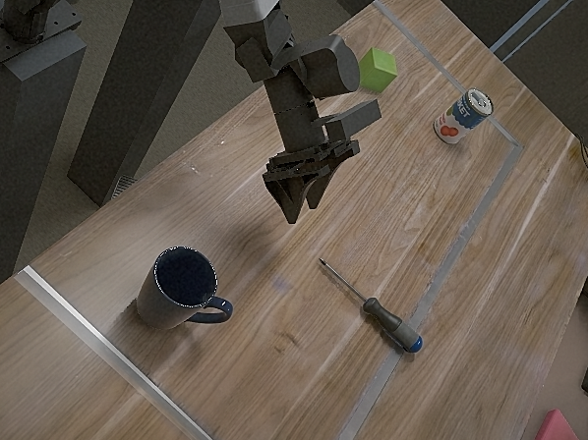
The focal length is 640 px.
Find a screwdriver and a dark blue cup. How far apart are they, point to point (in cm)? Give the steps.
Screwdriver: pixel (412, 339), depth: about 100.3 cm
Dark blue cup: pixel (181, 298), depth: about 87.5 cm
Gap across the image: about 36.0 cm
Depth gap = 100.3 - 87.5 = 12.8 cm
Total distance = sqrt(gap across the image^2 + depth gap^2) = sqrt(36.0^2 + 12.8^2) = 38.2 cm
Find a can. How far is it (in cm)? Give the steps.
Location: (467, 116)
Edge pixels: (452, 104), (473, 128)
Size in pixels = sqrt((473 - 452)^2 + (128 - 104)^2) = 32 px
Actual size: about 6.4 cm
Distance from the camera = focal length * actual size / size in pixels = 640 * 6.4 / 32 = 128.0 cm
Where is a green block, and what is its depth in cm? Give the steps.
Location: (377, 77)
Edge pixels: (370, 89), (384, 51)
Size in pixels = sqrt((384 - 370)^2 + (89 - 51)^2) = 40 px
Actual size: about 7.6 cm
Distance from the camera = focal length * actual size / size in pixels = 640 * 7.6 / 40 = 121.6 cm
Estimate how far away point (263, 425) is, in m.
0.86
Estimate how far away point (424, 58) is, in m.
1.42
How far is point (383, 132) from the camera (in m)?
1.24
